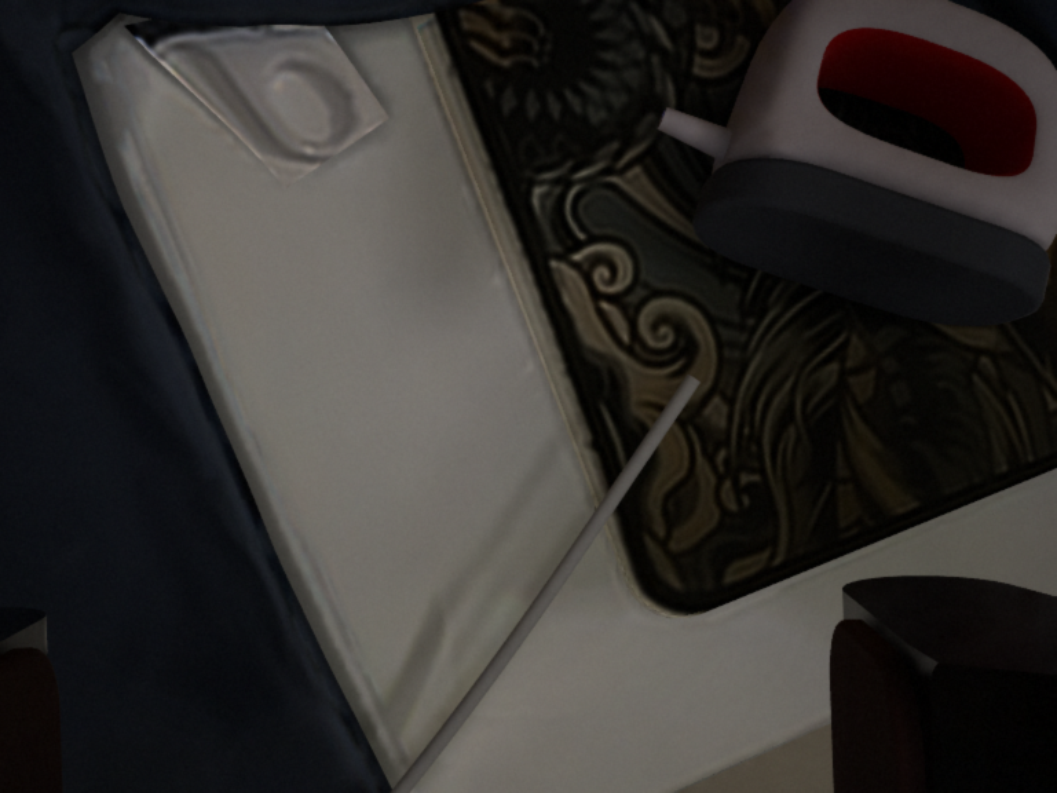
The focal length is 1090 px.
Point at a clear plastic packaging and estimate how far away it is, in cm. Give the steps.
Pixel: (303, 77)
Endpoints: (214, 114), (302, 26)
Span in the image = √((302 - 214)² + (114 - 26)²) = 124 px
True span ≈ 3.9 cm
Distance = focal length × true span / span in the image = 1090 × 3.9 / 124 = 34.3 cm
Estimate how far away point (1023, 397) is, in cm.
37.1
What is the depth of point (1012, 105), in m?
0.33
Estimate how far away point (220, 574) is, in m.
0.34
